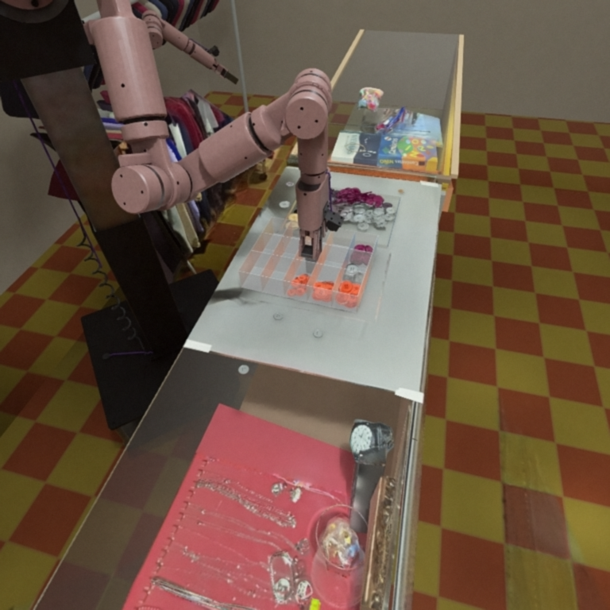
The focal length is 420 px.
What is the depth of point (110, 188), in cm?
111.1
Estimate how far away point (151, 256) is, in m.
1.297
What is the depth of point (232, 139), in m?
0.607
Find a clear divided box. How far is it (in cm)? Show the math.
Pixel: (271, 267)
Endpoints: (251, 248), (369, 274)
Size in the image = sqrt((369 - 251)^2 + (274 - 248)^2) = 121 px
Actual size ≈ 24.7 cm
Distance from the camera = focal length * actual size / size in the image = 420 * 24.7 / 121 = 85.7 cm
